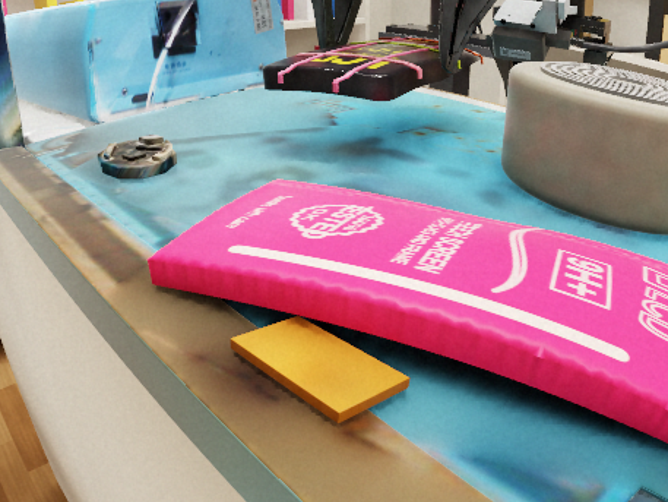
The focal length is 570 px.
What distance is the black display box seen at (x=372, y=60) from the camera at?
Around 28.3 cm
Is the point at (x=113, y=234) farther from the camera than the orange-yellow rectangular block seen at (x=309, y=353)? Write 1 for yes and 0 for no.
1
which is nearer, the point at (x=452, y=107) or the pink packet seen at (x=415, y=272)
The pink packet seen at (x=415, y=272)
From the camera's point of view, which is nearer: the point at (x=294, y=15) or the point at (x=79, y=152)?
The point at (x=79, y=152)
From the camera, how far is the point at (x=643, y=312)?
Around 14.3 cm
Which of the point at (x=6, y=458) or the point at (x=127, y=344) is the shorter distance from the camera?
The point at (x=127, y=344)
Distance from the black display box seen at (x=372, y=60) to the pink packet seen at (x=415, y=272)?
Around 16.6 cm
